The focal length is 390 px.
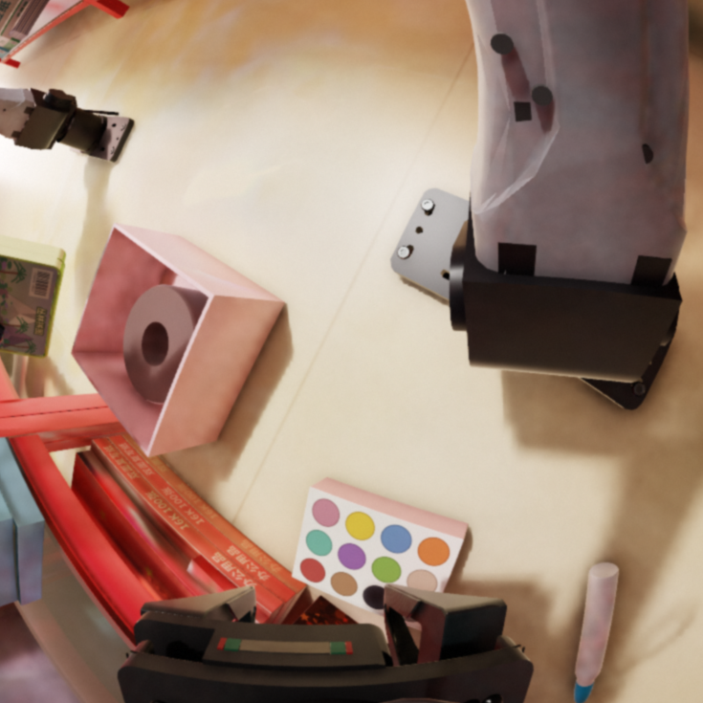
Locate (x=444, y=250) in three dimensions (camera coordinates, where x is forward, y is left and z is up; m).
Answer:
(0.254, -0.064, 0.069)

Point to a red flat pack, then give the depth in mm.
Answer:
[157,461], 367 mm

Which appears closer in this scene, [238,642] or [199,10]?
[238,642]

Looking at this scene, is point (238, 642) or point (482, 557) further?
point (482, 557)

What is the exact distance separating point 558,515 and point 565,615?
90 millimetres

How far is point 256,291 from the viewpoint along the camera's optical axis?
0.989 ft

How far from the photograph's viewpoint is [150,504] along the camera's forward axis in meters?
0.300

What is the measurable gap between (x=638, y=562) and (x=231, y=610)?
280 mm

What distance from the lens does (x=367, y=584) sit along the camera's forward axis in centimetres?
25.1

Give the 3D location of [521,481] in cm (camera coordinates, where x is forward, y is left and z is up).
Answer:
(24.1, -12.0, -8.8)

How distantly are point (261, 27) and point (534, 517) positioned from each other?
56.5 centimetres

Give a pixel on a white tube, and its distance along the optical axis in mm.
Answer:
(604, 578), 191 mm

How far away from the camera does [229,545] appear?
0.303 m

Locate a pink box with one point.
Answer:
[226,350]

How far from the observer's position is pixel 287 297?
1.034ft

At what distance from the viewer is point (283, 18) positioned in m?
0.328

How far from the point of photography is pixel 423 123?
27.1 centimetres

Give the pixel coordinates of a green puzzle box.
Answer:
(9,265)

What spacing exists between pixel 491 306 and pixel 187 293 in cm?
27.2

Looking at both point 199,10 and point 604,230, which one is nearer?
point 604,230

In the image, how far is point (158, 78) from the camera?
0.410 m
